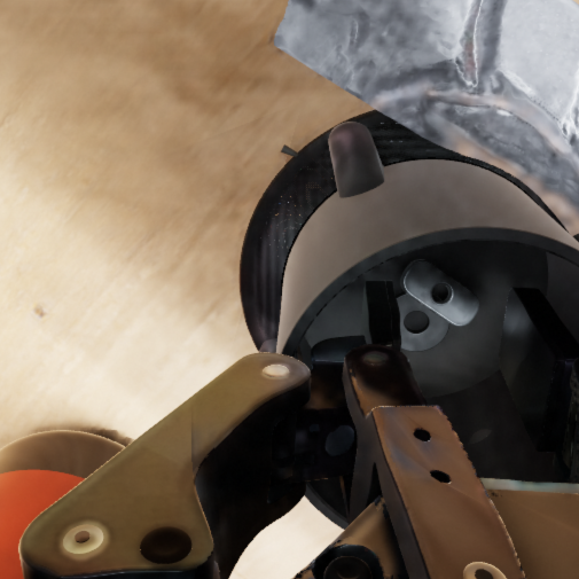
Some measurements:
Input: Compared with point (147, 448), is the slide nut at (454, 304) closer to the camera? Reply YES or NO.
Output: NO
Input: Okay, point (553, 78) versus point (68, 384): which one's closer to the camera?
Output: point (553, 78)
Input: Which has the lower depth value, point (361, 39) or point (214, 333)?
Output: point (361, 39)
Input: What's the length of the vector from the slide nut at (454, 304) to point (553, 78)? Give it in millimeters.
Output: 65
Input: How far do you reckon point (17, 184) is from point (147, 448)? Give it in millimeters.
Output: 125
